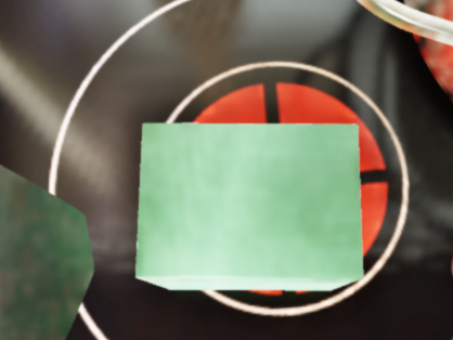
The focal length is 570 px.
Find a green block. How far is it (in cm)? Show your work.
Position in the image: (229, 208)
Edges: (138, 206), (360, 206)
Size in the image = 360 − 138 = 222 px
True size ≈ 3.7 cm
Distance from the camera = focal length × true size ÷ size in the image = 570 × 3.7 ÷ 222 = 9.5 cm
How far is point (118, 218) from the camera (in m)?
0.132
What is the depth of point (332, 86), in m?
0.139
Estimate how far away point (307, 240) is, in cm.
9.3
